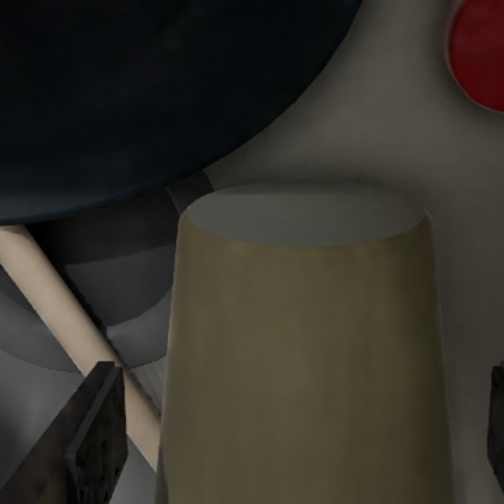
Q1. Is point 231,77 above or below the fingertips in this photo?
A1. above

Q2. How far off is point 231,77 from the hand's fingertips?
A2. 0.083 m

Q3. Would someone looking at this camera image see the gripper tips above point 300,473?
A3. yes

